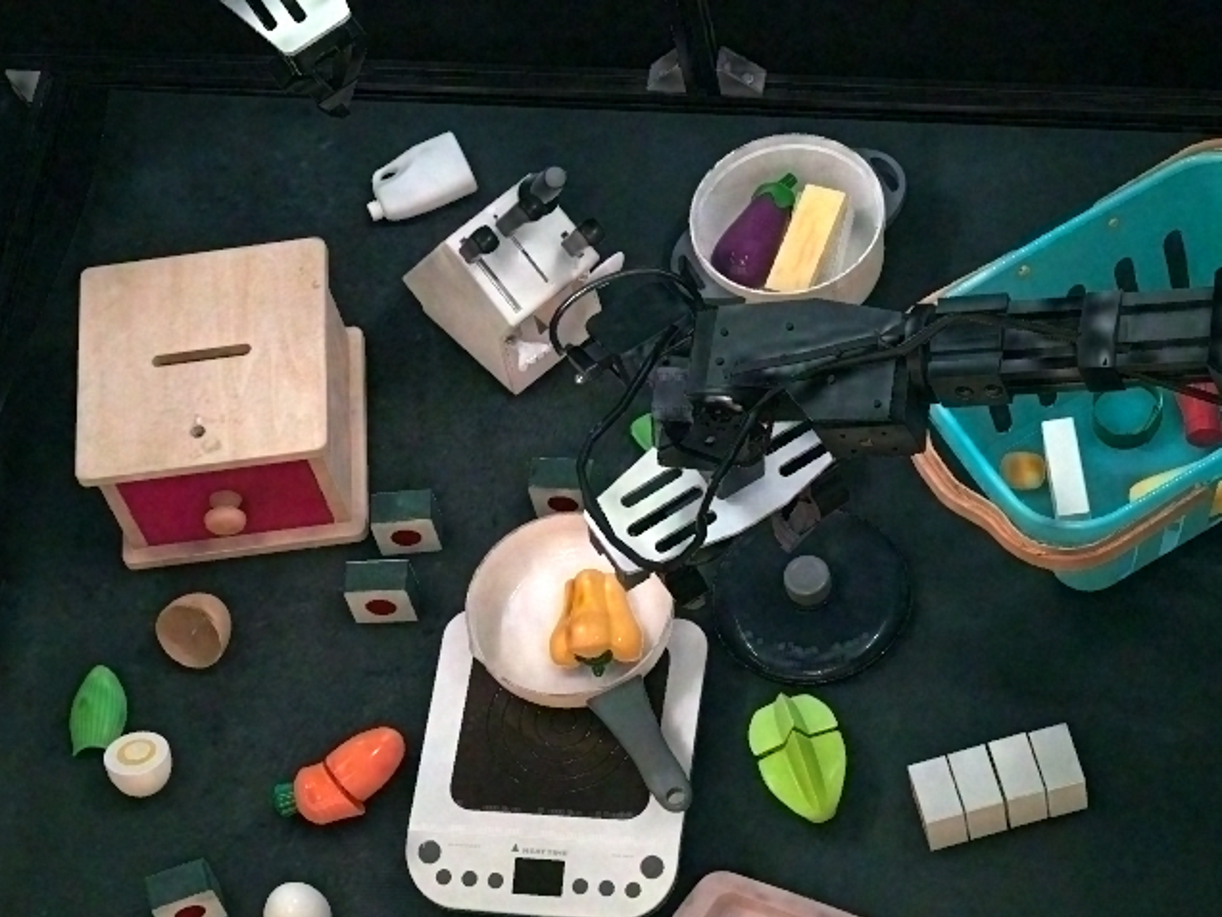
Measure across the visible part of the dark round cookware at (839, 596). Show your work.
Physical span ~ 11.5 cm
Endpoints: (713, 614), (912, 586)
Apparent span = sqrt((912 - 713)**2 + (614 - 586)**2) = 201 px
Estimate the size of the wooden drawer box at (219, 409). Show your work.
Physical span ~ 18.3 cm
Endpoints: (200, 252), (238, 557)
Apparent span = sqrt((238 - 200)**2 + (557 - 252)**2) = 307 px
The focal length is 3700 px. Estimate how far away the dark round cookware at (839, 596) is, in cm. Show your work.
Distance from the camera = focal length * physical span / apparent span = 3700 * 11.5 / 201 = 211.7 cm
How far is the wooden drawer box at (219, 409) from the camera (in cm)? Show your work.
Distance from the camera = focal length * physical span / apparent span = 3700 * 18.3 / 307 = 220.6 cm
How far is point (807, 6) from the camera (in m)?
2.247
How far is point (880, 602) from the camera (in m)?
2.101
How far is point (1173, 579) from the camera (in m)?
2.089
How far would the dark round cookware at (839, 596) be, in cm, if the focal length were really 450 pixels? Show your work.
Distance from the camera = focal length * physical span / apparent span = 450 * 11.5 / 201 = 25.7 cm
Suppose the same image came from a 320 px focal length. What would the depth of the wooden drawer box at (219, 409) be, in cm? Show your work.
Distance from the camera = focal length * physical span / apparent span = 320 * 18.3 / 307 = 19.1 cm
